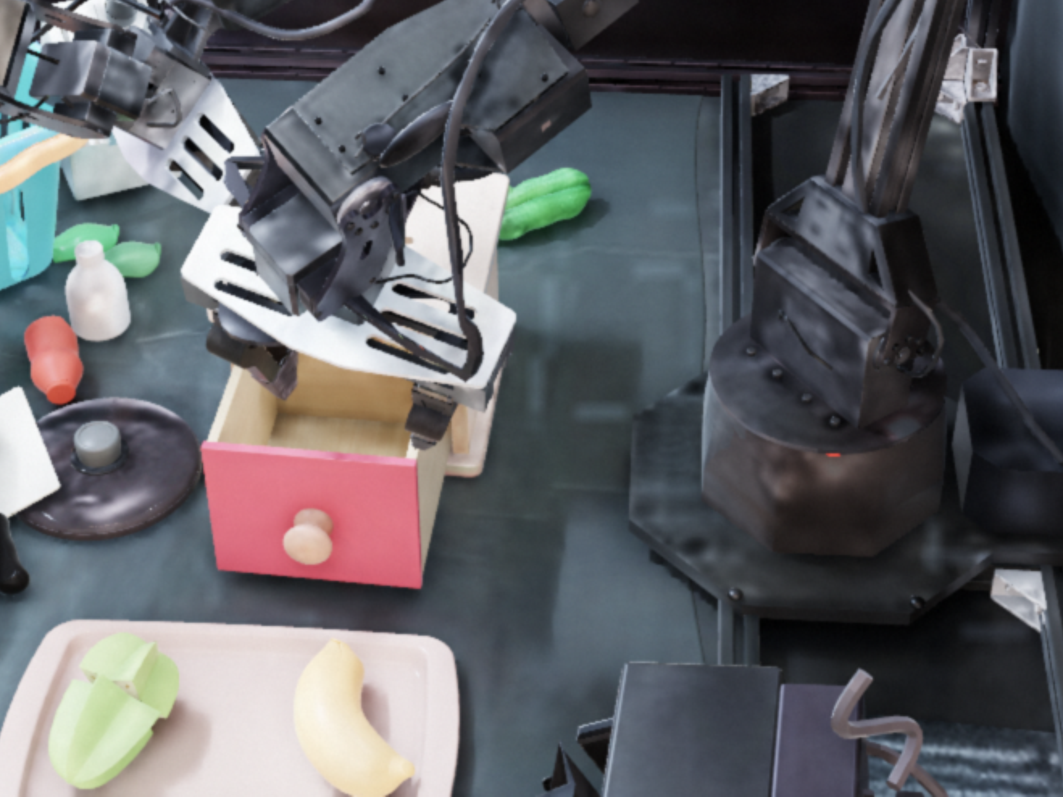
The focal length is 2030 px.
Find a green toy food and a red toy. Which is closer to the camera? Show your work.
Green toy food: at (100, 731), depth ≈ 98.0 cm
Red toy: at (65, 365), depth ≈ 120.8 cm
Compare the depths: 98.0 < 120.8
Closer: green toy food
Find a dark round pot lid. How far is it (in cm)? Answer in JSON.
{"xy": [129, 442], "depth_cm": 117.0}
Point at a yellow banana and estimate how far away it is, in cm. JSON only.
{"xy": [347, 741], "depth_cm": 96.9}
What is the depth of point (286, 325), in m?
0.91
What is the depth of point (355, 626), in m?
1.07
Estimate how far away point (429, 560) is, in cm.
110.7
